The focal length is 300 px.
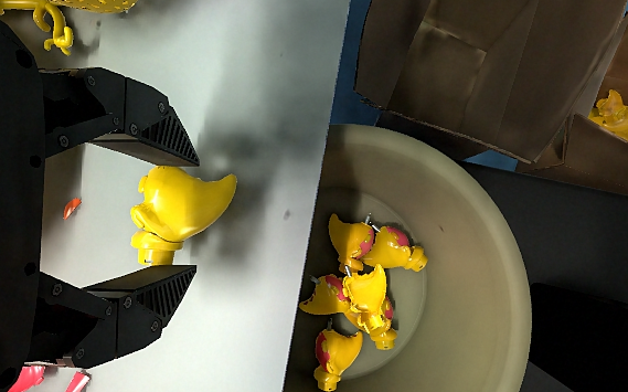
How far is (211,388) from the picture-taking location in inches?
8.42

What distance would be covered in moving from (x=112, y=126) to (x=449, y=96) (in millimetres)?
1031

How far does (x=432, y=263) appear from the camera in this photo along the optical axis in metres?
0.385

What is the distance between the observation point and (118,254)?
8.73 inches

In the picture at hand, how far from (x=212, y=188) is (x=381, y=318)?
0.260 m

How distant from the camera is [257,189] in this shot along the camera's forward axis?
22.4 cm

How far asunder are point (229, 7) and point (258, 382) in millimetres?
282

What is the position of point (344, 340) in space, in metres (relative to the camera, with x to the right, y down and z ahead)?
(0.038, 0.182, 0.379)

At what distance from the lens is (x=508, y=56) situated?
77.9cm

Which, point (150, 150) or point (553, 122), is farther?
point (553, 122)

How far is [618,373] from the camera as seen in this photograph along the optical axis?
16.75 inches

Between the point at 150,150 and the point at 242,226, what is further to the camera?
the point at 242,226

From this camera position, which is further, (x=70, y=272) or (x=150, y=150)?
(x=70, y=272)

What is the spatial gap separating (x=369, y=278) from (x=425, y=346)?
10.1 cm

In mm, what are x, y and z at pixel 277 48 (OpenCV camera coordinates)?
(-28, -112, 232)

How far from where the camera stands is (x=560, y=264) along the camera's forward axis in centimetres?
62.6

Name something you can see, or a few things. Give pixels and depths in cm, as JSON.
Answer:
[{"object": "yellow half shell", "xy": [166, 208], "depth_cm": 18.4}, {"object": "toy bodies", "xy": [359, 244], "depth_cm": 36.9}]

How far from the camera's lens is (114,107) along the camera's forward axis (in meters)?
0.115
